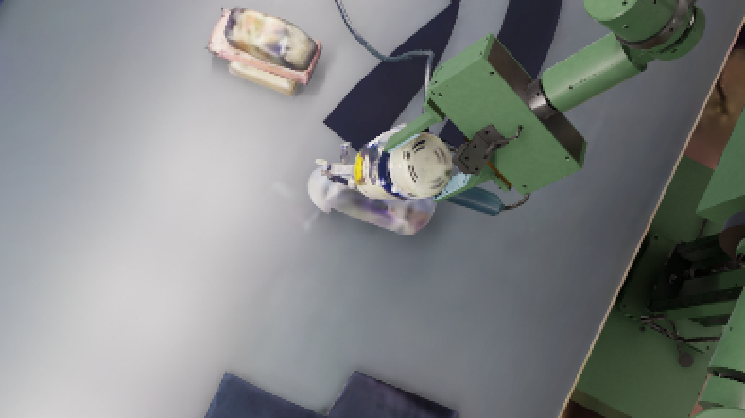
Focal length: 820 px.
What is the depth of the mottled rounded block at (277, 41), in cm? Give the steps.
Actual size: about 12.0 cm
Edge pixels: (227, 24), (315, 54)
Apparent size = sqrt((315 - 227)^2 + (54 - 24)^2) = 93 px
Distance from the camera = focal length * actual size / apparent size = 820 * 12.0 / 93 = 105.8 cm
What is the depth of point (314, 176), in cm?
106.9
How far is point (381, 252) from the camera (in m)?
1.107
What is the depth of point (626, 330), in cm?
157.1
